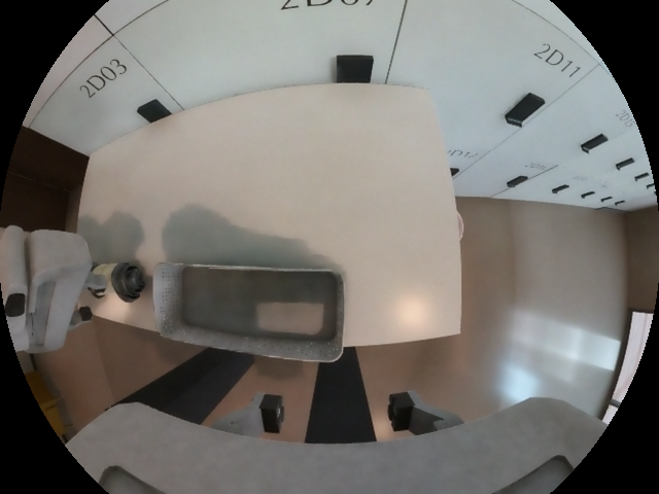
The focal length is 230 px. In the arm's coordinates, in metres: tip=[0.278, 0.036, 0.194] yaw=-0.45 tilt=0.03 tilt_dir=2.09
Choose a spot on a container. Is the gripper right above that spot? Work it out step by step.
Container: pixel (268, 327)
Where the gripper would land: (336, 328)
Offset right in the picture ~ -0.089 m
Offset up in the picture ~ -0.003 m
Picture right, in the arm's axes = (cos(yaw), sin(yaw)) = (cos(-0.45), sin(-0.45)) = (0.900, -0.435)
Picture up, in the arm's axes = (-sin(yaw), cos(yaw)) = (0.435, 0.900)
Move = offset right * picture right + offset up * picture up = -0.089 * (0.900, -0.435) + (-0.003) * (0.435, 0.900) = (-0.081, 0.036) m
Goal = tip + move = (0.278, 0.036) + (-0.081, 0.036) = (0.197, 0.072) m
Distance to move = sqrt((-0.081)**2 + 0.036**2) = 0.089 m
Lined up (within 0.02 m)? 0.089 >= 0.02, so no
